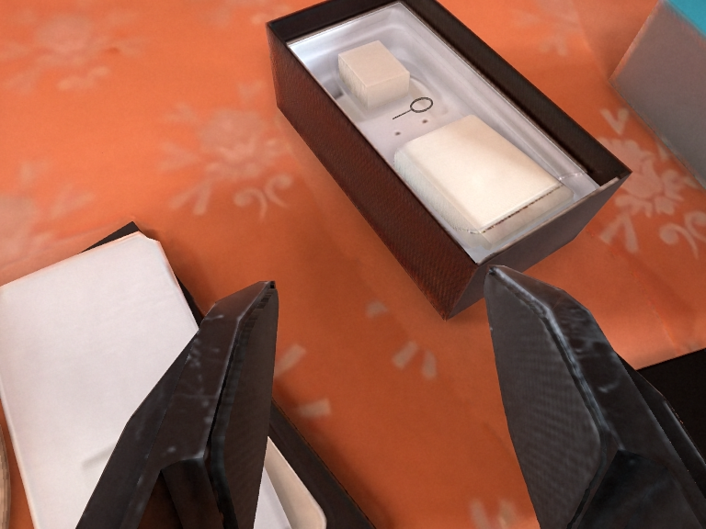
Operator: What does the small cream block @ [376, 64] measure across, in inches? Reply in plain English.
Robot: The width of the small cream block @ [376, 64] is 1.4 in.
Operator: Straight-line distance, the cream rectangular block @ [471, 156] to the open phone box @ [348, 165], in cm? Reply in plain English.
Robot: Taking depth into account, the cream rectangular block @ [471, 156] and the open phone box @ [348, 165] are 6.4 cm apart.
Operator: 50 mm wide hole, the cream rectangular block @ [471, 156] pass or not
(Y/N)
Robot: N
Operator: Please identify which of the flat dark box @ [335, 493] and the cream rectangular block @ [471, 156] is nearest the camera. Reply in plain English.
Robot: Between the flat dark box @ [335, 493] and the cream rectangular block @ [471, 156], the one closer to the camera is the flat dark box.
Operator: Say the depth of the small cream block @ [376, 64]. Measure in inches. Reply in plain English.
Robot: In this image, the depth of the small cream block @ [376, 64] is roughly 10.6 in.
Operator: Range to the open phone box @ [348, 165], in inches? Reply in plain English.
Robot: From the lens, the open phone box @ [348, 165] is about 10.0 in away.
